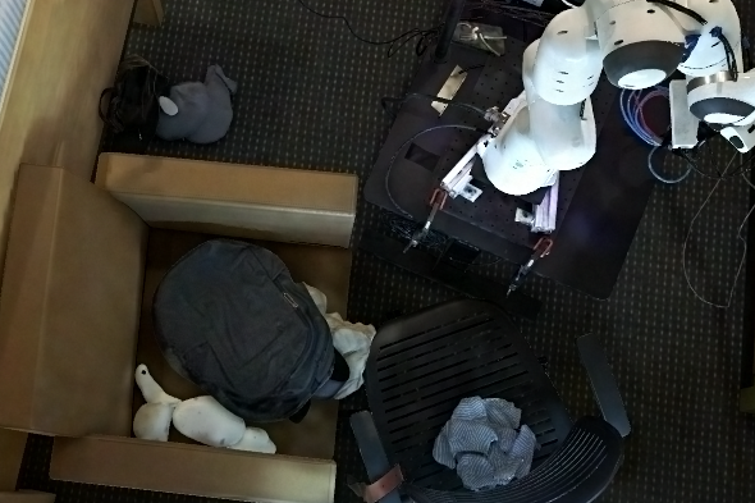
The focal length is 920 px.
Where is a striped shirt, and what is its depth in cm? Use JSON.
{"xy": [474, 430], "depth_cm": 217.8}
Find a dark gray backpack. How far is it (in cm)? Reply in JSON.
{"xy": [232, 311], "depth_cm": 221.1}
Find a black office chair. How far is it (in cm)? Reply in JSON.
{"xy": [389, 430], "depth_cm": 225.5}
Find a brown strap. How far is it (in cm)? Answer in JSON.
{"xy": [380, 484], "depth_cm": 199.4}
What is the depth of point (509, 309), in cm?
269.5
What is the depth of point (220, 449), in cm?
203.7
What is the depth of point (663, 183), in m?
2.834
